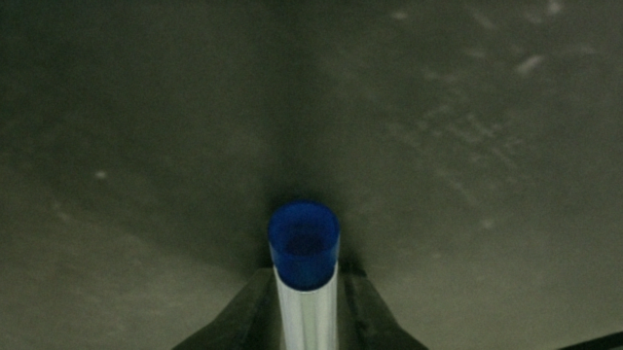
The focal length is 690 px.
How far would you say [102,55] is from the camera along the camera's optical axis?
9.5 centimetres

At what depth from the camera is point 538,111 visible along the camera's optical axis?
4.14 inches

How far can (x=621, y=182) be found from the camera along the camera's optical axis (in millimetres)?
121

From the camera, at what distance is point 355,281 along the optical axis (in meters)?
0.14

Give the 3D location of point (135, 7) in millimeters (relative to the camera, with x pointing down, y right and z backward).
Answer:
(-21, -22, -88)

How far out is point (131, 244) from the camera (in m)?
0.14

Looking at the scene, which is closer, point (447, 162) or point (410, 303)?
point (447, 162)

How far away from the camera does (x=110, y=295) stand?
15.8cm

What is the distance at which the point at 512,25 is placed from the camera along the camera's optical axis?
0.298 feet

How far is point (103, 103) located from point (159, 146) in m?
0.01

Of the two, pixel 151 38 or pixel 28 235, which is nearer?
pixel 151 38

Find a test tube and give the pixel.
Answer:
(318, 312)

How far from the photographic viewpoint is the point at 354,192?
12.3 centimetres

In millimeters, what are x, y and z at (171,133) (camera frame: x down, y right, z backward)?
(-7, -22, -110)

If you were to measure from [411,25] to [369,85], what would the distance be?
12mm

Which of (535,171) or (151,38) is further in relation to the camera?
(535,171)

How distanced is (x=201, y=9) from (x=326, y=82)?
21 millimetres
